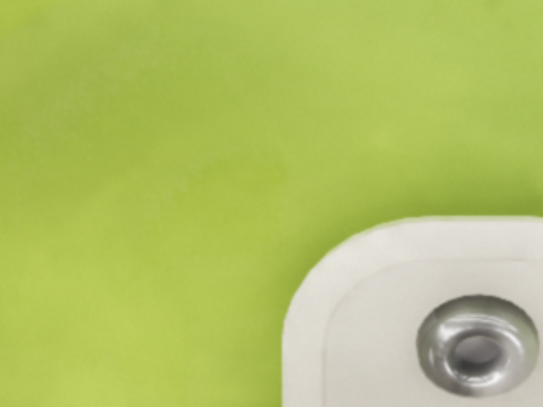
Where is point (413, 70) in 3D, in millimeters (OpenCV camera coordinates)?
(13, -12, 142)

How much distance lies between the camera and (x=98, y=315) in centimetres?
15.7

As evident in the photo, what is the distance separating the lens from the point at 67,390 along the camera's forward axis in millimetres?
161

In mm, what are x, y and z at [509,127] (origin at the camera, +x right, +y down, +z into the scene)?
(23, -7, 145)

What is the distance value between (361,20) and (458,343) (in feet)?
0.101

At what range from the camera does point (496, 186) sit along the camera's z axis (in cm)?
14.8

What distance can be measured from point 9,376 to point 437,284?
5.3cm

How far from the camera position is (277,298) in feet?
0.510

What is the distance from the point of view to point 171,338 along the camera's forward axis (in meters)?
0.158

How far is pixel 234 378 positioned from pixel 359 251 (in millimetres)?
39

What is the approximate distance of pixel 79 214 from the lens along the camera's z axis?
0.491 ft

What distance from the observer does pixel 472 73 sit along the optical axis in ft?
0.464

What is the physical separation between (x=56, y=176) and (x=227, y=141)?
16 millimetres

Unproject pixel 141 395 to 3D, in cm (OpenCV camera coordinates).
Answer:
(-1.4, 2.0, 16.1)

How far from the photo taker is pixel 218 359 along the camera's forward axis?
15.9 centimetres

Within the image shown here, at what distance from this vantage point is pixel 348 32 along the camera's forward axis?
138mm
